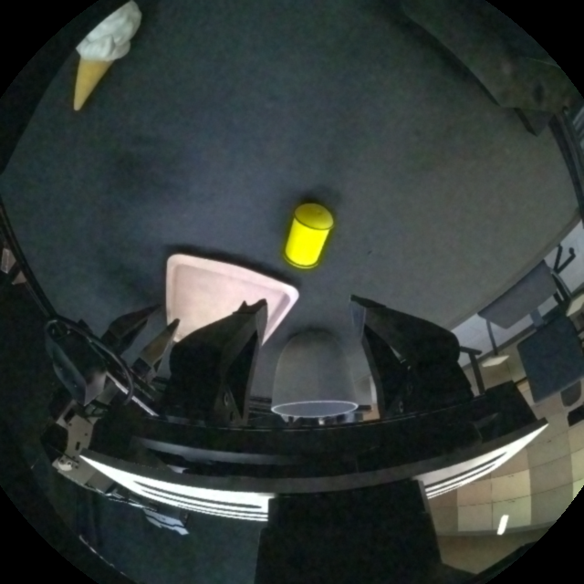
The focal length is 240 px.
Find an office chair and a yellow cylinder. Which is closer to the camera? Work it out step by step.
Office chair: at (544, 358), depth ≈ 81.2 cm
Yellow cylinder: at (313, 225), depth ≈ 17.0 cm
Comparison: 17.0 < 81.2
Closer: yellow cylinder
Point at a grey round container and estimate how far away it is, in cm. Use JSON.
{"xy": [301, 392], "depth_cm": 27.7}
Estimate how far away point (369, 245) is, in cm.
22.4
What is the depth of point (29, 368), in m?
0.270
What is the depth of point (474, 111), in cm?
10.9
